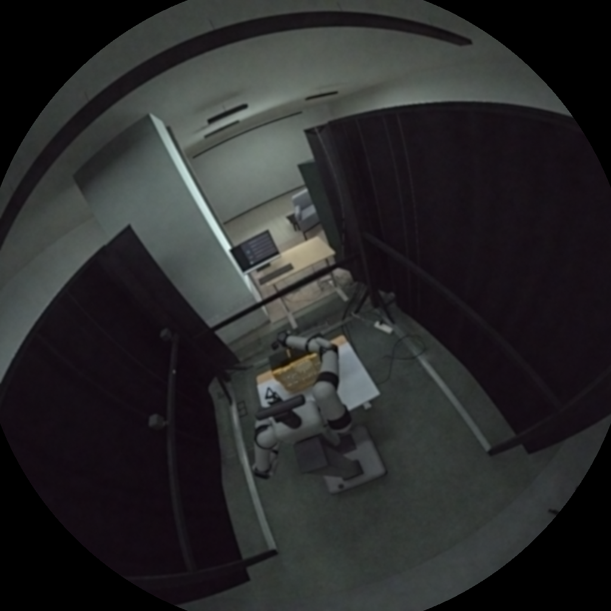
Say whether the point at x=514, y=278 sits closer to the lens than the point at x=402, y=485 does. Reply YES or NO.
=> YES.
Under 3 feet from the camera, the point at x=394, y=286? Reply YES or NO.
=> NO.
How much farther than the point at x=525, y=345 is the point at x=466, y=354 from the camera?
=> Around 2.5 feet.
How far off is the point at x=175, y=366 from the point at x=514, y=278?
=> Around 8.0 feet.
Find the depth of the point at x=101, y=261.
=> Around 4.6 feet.
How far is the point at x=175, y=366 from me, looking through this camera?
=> Around 5.4 feet.
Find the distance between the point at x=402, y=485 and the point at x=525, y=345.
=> Around 4.5 feet.
